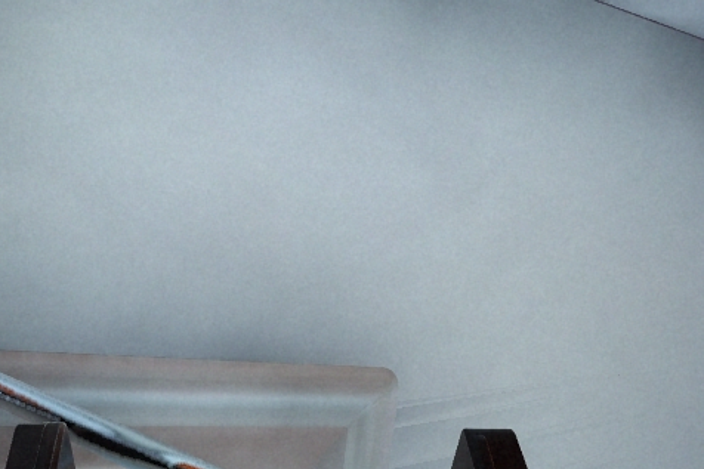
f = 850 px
Question: Does the hand's line of travel pass pixel (188,18) at a distance of 0.9 cm or less?
Answer: Nope.

Question: hmm, pixel (672,289)... left of my hand or right?
Answer: Right.

Question: how far do I still have to push forward to be even with pixel (672,289)
I need it in cm.
Answer: 16 cm.

